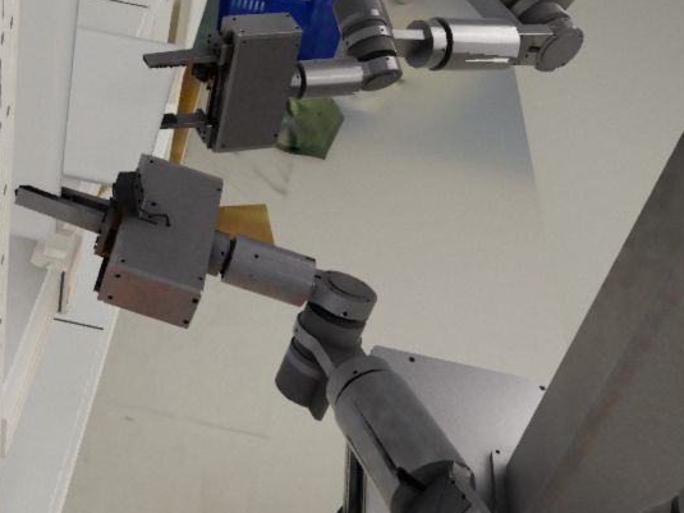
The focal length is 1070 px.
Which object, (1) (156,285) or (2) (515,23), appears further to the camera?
(2) (515,23)

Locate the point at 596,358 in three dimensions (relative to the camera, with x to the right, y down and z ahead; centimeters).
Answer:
(28.8, 11.6, 131.4)

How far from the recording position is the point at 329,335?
3.210 feet

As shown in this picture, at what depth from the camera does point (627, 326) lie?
124.4 centimetres

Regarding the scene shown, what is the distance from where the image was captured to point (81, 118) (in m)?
1.125

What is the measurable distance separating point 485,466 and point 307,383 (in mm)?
643

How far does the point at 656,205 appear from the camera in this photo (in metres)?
1.231

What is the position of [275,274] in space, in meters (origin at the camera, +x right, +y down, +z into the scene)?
(-0.060, 0.016, 0.955)

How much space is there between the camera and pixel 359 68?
51.16 inches

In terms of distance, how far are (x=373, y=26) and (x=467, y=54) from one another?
14.6cm

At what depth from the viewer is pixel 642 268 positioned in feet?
4.050

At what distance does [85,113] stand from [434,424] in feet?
1.718

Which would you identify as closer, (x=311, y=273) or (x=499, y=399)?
(x=311, y=273)

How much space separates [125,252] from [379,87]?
0.554 meters

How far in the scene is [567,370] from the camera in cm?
140.2

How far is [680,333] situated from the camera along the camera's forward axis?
119.9cm

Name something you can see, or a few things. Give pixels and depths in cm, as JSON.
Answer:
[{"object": "shelf clip", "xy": [60, 243], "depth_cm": 95.6}]
